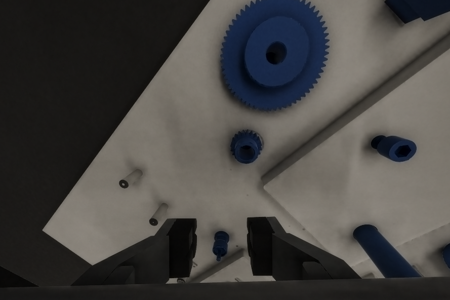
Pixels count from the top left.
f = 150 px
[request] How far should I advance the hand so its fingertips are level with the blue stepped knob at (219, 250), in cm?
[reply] Approximately 5 centimetres
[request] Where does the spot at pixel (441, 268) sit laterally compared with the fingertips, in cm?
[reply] Right by 19 centimetres
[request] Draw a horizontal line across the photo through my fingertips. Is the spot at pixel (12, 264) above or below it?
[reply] Below
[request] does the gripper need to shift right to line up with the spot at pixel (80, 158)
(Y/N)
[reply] N
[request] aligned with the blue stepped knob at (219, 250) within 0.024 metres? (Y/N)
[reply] N
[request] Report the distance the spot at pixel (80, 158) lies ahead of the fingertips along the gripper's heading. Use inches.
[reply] Approximately 3 inches
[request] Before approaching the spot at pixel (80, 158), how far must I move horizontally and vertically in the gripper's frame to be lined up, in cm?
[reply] Left by 14 centimetres, up by 3 centimetres
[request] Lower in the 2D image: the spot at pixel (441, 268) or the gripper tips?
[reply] The spot at pixel (441, 268)
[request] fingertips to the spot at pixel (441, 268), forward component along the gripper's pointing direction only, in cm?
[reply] Approximately 5 centimetres
